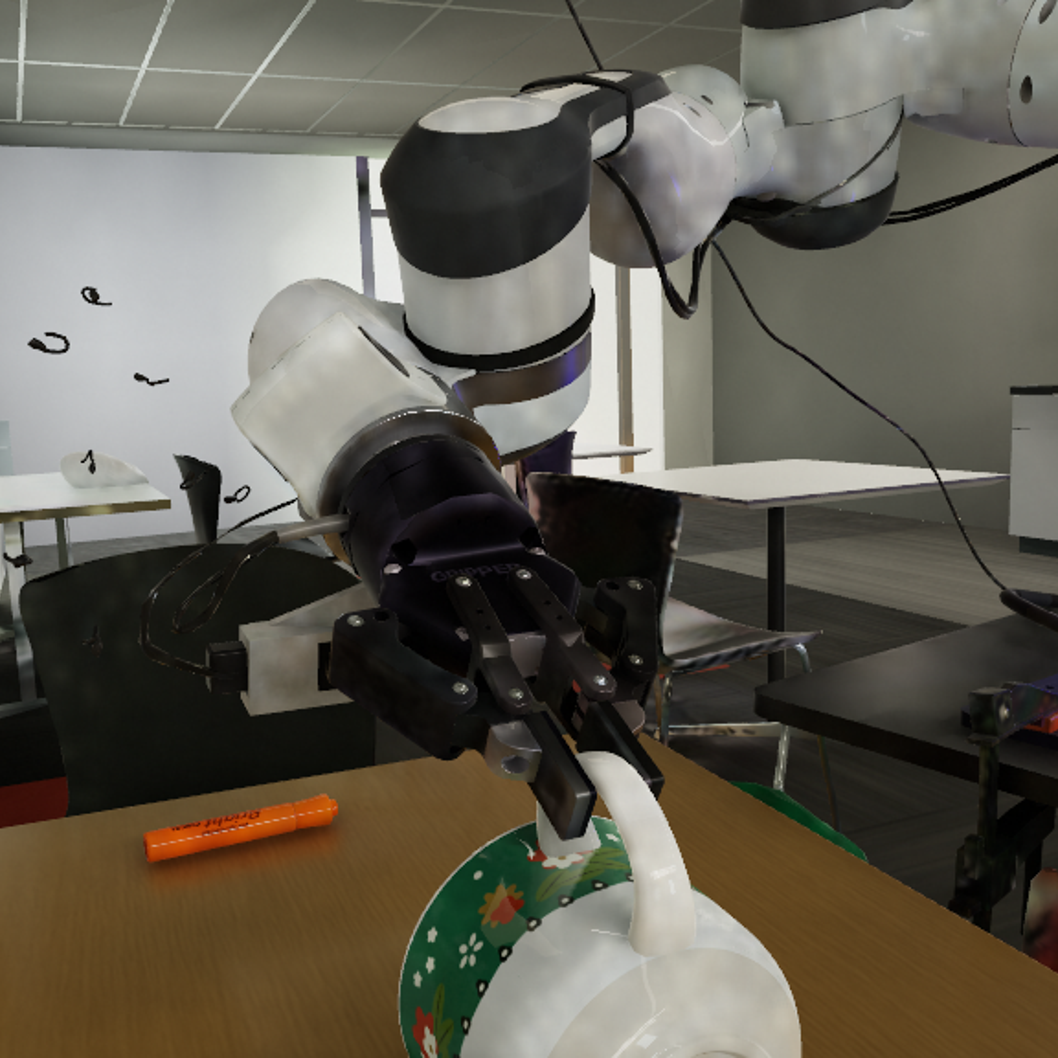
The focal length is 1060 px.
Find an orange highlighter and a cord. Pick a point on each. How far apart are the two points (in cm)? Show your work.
Orange highlighter: pixel (243, 829), depth ≈ 66.0 cm
Cord: pixel (1020, 601), depth ≈ 87.9 cm
Gap in the image plane ≈ 62.3 cm
Depth gap = 87.9 - 66.0 = 21.9 cm
Straight-line distance = sqrt(gap in the image plane^2 + depth gap^2) = sqrt(62.3^2 + 21.9^2) = 66.0 cm
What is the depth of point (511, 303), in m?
0.50
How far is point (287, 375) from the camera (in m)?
0.42
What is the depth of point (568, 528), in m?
2.07
